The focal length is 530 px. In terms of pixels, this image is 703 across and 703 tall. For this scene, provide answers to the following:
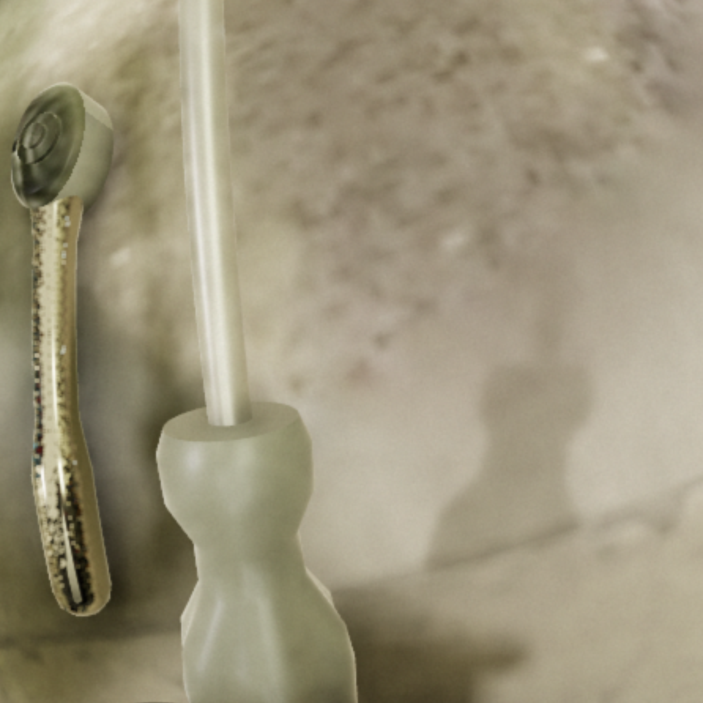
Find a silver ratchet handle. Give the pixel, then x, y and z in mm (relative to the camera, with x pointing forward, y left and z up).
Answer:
[73,123], at (125, 76, 65)

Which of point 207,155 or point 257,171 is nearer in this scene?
point 207,155

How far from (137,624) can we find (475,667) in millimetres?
98

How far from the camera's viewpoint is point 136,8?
0.15 metres

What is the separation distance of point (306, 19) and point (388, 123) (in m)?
0.05

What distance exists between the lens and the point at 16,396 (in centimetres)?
14.7

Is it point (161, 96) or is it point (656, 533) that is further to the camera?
point (161, 96)

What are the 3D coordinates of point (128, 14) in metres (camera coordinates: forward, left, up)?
(0.150, 0.075, 0.120)

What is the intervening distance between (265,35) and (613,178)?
10.6 cm

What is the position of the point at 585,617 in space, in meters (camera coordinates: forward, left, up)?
(0.114, -0.061, -0.066)

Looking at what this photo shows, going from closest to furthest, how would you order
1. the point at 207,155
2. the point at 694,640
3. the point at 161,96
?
the point at 207,155 → the point at 694,640 → the point at 161,96

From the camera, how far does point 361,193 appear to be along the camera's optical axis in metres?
0.13

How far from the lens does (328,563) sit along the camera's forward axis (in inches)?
4.99

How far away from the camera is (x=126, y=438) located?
13.8 centimetres

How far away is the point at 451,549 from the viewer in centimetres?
12.2

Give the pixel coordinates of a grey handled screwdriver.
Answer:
[251, 492]

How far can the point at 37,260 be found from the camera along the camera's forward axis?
128mm

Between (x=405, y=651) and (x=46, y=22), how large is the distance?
250mm

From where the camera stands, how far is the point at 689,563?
0.363 ft
